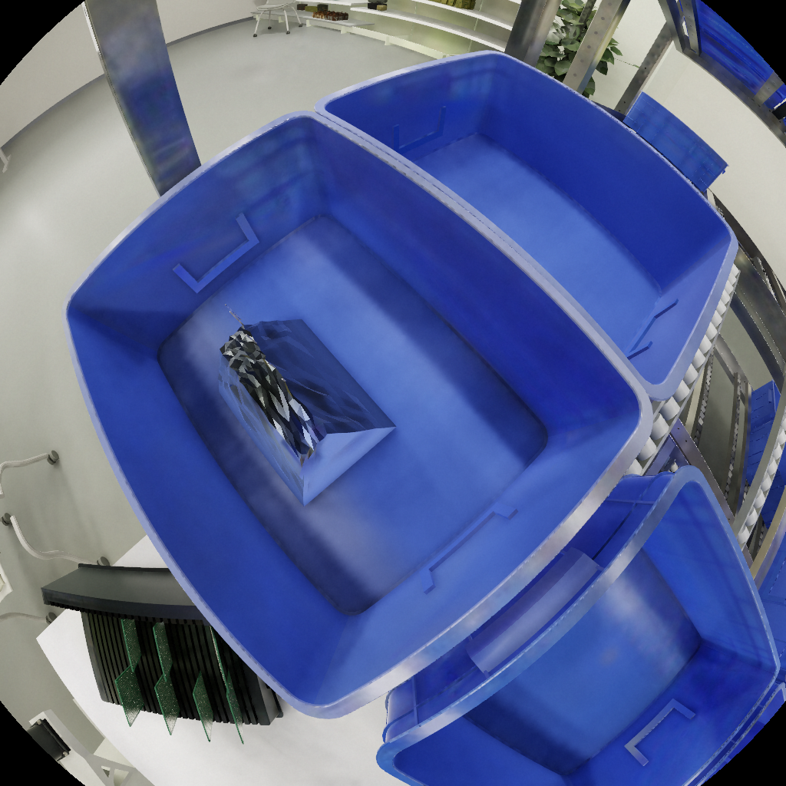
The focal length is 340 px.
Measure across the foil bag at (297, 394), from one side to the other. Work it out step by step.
Real size ≈ 12.4 cm
Opposite edges: (249, 436), (337, 360)
Apparent size = √((337 − 249)² + (436 − 360)²) = 116 px
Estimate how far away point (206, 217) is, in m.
0.291
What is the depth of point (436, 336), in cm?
37.8
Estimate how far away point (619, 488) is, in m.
0.247
